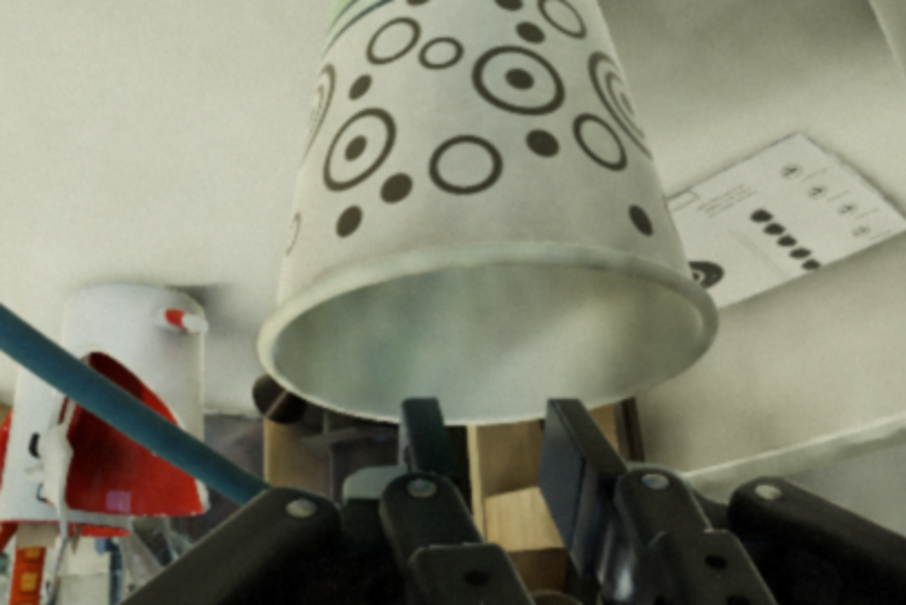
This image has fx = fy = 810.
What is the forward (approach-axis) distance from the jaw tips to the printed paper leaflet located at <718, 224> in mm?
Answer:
Still 181 millimetres.
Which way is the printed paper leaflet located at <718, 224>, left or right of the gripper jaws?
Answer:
Right, as far as I can tell.
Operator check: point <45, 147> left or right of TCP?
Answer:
Looks like left.
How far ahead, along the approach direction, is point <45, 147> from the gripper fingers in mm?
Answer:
141 millimetres more.
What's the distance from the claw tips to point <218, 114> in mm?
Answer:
Looks like 159 millimetres.
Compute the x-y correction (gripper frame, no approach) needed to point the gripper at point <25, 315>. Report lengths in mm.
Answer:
Move 215 millimetres left and 53 millimetres down.
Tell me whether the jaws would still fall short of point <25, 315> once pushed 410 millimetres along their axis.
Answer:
No.
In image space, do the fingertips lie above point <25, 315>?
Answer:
No.
